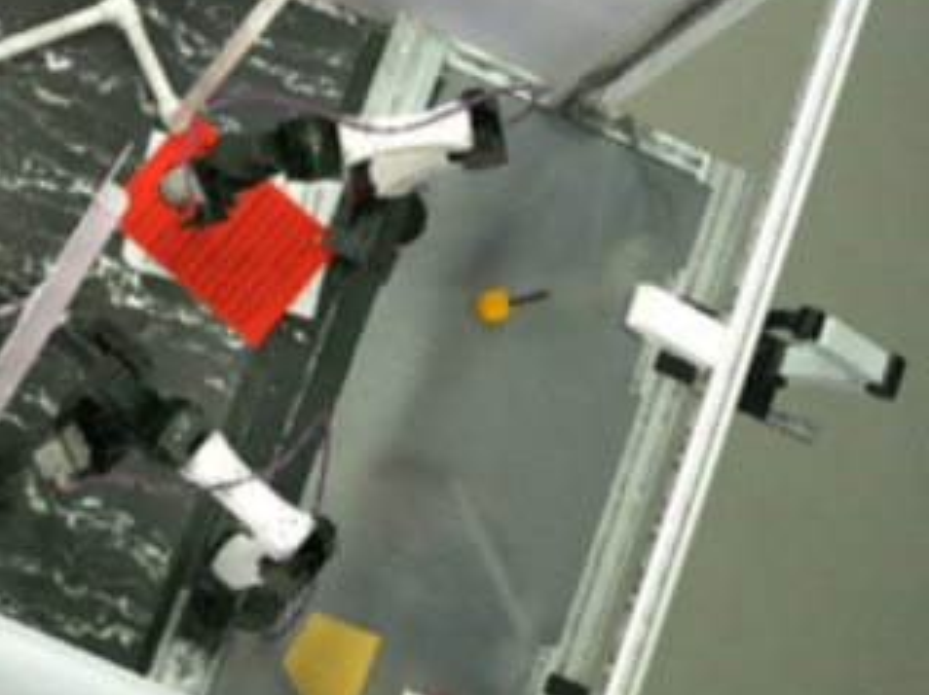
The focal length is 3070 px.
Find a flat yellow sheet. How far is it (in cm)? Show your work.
Location: (331, 667)
Edge pixels: (289, 651), (364, 679)
Size in the image = √((364 - 289)² + (679 - 651)²) = 80 px
True size ≈ 11.6 cm
Distance from the camera = focal length · true size / size in the image = 3070 · 11.6 / 80 = 445.1 cm
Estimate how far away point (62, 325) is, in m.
4.376
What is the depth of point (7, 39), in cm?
447.3
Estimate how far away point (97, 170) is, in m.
4.481
